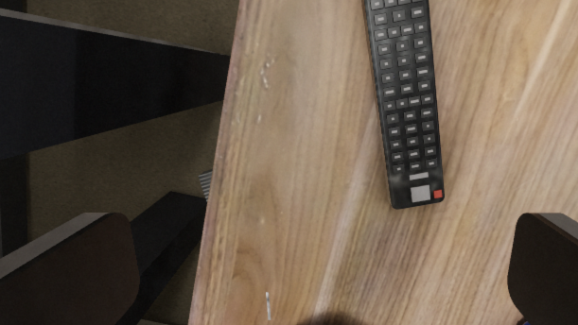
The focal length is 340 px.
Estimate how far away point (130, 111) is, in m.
0.568
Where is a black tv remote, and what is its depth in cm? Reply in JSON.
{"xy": [393, 44], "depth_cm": 22.4}
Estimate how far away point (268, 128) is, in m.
0.258
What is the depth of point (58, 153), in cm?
116.6
